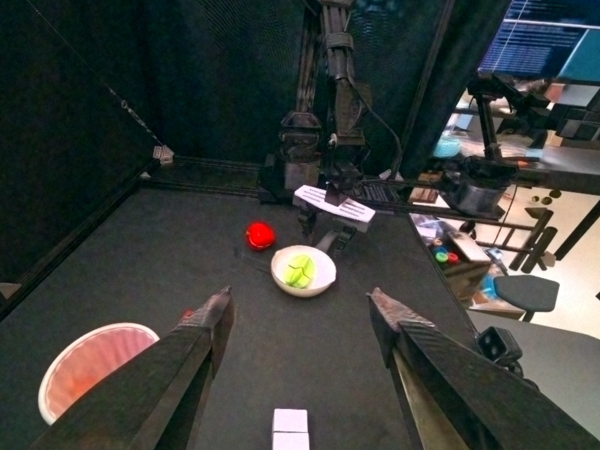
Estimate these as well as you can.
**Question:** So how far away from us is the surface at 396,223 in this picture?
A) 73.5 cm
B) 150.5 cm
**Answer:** A) 73.5 cm

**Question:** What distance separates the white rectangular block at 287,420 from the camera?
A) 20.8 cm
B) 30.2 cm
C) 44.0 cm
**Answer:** B) 30.2 cm

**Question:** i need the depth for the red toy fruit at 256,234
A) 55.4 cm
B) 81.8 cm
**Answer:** A) 55.4 cm

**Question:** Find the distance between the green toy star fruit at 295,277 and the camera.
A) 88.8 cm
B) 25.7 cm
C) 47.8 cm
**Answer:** C) 47.8 cm

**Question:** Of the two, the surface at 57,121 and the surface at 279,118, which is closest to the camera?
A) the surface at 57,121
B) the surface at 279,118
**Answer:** A) the surface at 57,121

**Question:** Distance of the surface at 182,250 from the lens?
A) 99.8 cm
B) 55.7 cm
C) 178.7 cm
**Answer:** B) 55.7 cm

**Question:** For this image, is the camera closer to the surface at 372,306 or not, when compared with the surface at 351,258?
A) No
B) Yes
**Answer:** B) Yes

